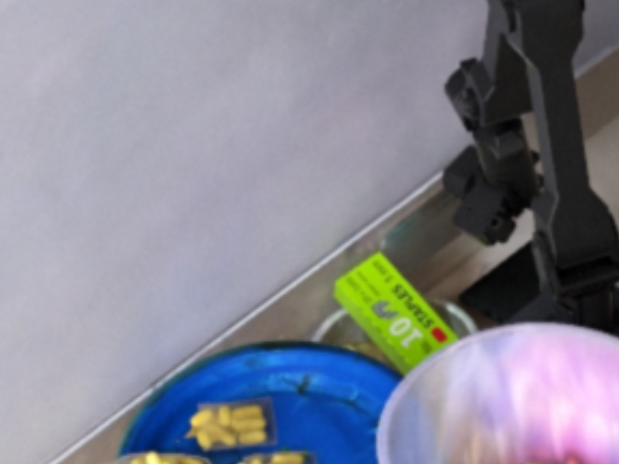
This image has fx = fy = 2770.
Tell me the distance between the camera and the spot at <211, 121>. (in centimetres) Say it as you would aloud.
Answer: two hundred ninety-four centimetres
camera to the spot at <594, 170> distance pls
(in centimetres) Say it as you would aloud.
Answer: three hundred forty-two centimetres
What's the z-distance of the spot at <381, 258> from the camera? (in centimetres) Say it as you would aloud.
Answer: three hundred nineteen centimetres
depth of the spot at <110, 288>
(in centimetres) Say it as you would aloud.
Answer: two hundred ninety-three centimetres
